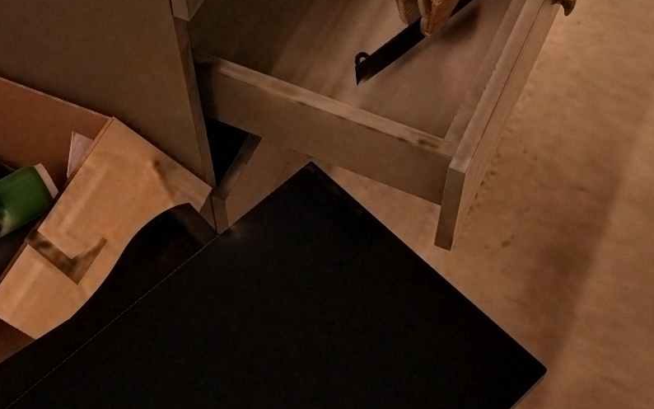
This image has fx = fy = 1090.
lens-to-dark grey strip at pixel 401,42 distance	1.27 meters
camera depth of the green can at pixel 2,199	1.36 meters
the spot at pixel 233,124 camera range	1.28 meters
